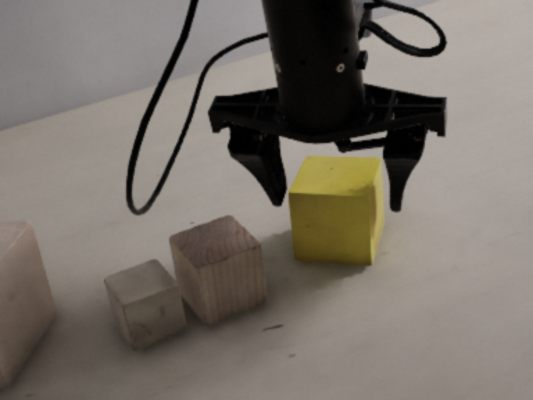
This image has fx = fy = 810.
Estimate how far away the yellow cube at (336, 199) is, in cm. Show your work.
Actual span ~ 8.2 cm
Endpoints: (336, 157), (336, 263)
Span in pixels = 263 - 157 = 106 px
Distance from the camera = focal length * actual span / span in pixels = 810 * 8.2 / 106 = 62.7 cm
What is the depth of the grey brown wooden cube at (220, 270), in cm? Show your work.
Actual span ~ 6.8 cm
Endpoints: (204, 223), (236, 313)
Span in pixels = sqrt((236 - 204)**2 + (313 - 223)**2) = 96 px
Distance from the camera = focal length * actual span / span in pixels = 810 * 6.8 / 96 = 57.4 cm
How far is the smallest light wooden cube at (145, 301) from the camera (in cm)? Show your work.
Actual span ~ 5.4 cm
Endpoints: (132, 266), (160, 339)
Span in pixels = sqrt((160 - 132)**2 + (339 - 266)**2) = 78 px
Distance from the camera = focal length * actual span / span in pixels = 810 * 5.4 / 78 = 56.1 cm
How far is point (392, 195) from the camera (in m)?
0.578
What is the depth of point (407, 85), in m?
0.884
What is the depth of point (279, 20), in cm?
48.6
